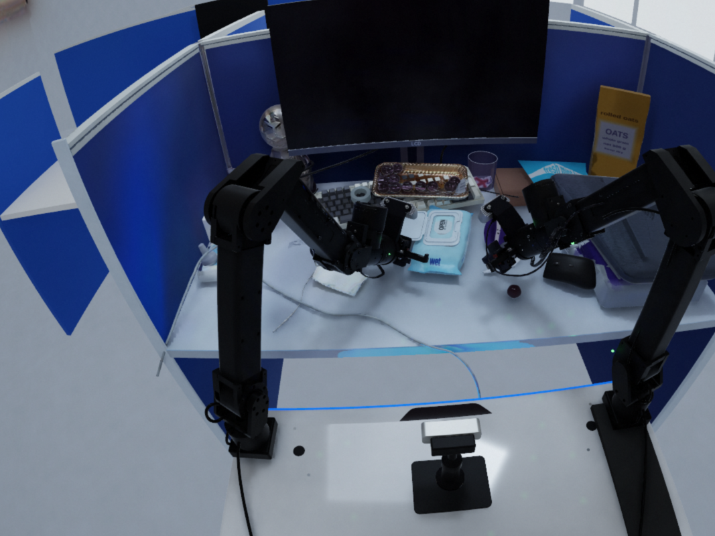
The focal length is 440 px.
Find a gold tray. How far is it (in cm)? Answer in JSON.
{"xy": [390, 171], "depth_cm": 108.4}
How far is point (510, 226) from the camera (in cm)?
78.4
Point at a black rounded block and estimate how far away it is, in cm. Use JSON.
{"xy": [562, 264], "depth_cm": 86.5}
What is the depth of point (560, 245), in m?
0.70
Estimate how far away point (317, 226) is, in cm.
62.1
